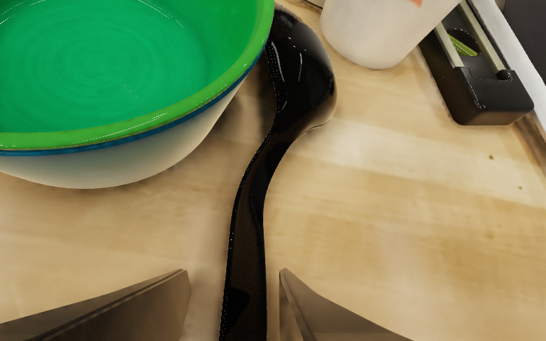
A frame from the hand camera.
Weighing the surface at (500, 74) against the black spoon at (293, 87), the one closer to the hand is the black spoon.
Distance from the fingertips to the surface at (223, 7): 9.9 cm.
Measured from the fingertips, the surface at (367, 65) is 13.5 cm away.
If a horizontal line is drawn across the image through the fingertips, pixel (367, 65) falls above it.
